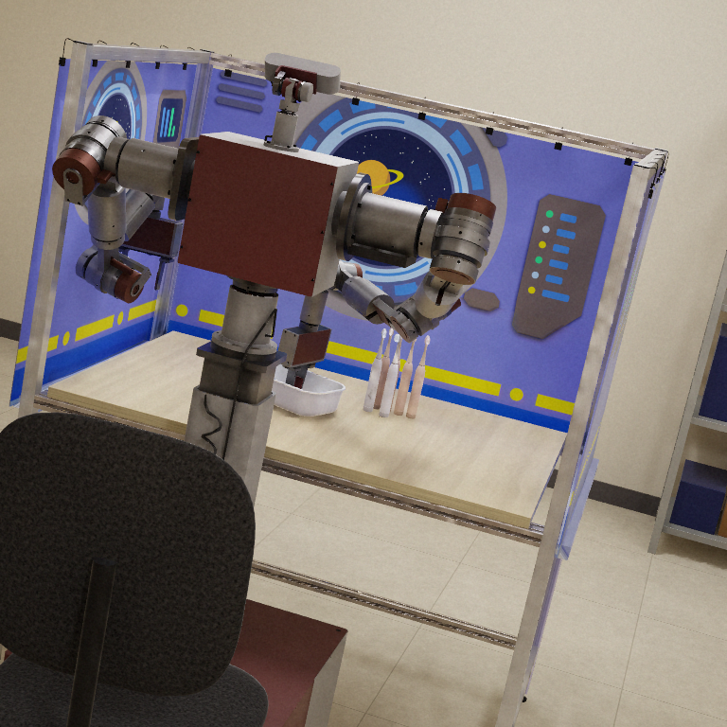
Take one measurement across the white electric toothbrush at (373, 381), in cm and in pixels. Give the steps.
Actual size ≈ 21.1 cm
Edges: (367, 411), (385, 328)
Size in the image = √((385 - 367)² + (411 - 328)²) = 85 px
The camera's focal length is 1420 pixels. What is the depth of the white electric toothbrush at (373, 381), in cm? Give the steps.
Distance = focal length · actual size / size in the image = 1420 · 21.1 / 85 = 352.5 cm
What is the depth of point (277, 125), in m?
2.771
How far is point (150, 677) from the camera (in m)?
2.142
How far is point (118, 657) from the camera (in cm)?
213.6
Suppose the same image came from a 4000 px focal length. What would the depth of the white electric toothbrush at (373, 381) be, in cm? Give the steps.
Distance = focal length · actual size / size in the image = 4000 · 21.1 / 85 = 992.9 cm
